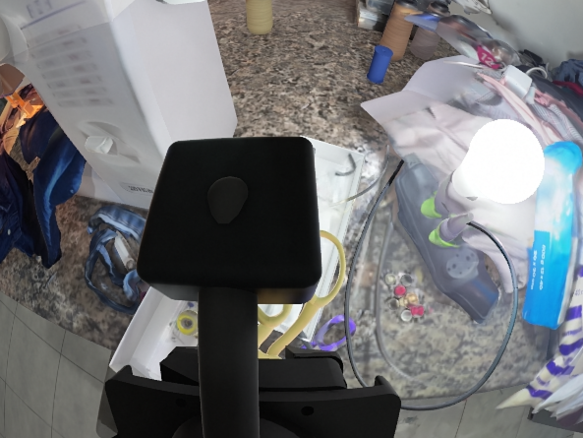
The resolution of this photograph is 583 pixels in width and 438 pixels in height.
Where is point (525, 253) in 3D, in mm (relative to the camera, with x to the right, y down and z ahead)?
(288, 40, 246)

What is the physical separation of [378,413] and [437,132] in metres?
0.297

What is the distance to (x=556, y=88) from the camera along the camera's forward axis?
289 mm

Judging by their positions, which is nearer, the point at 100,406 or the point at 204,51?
the point at 204,51

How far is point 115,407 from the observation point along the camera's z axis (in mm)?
67

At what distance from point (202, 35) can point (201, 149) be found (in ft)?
0.640

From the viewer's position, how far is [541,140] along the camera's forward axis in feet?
0.807

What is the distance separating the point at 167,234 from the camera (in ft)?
0.181

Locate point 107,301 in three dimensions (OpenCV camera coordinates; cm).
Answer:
(-20.9, 9.4, 25.1)

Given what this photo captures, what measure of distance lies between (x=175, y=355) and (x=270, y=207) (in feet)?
0.256

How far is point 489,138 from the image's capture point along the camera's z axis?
0.134m

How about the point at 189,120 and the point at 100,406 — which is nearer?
the point at 189,120

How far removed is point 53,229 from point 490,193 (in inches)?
17.04

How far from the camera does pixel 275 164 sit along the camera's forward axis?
6.5 cm

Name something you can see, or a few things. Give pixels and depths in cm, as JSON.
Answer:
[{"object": "dark cord", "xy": [505, 341], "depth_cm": 14.6}, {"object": "yellow handled scissors", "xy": [311, 309], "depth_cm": 17.8}, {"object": "white light bulb", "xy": [488, 173], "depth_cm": 13.8}, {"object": "blue plastic packet", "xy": [553, 224], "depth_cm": 21.2}]

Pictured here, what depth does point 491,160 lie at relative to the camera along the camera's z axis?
13.3 centimetres

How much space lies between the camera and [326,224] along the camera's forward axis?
0.300m

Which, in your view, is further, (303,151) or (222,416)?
(303,151)
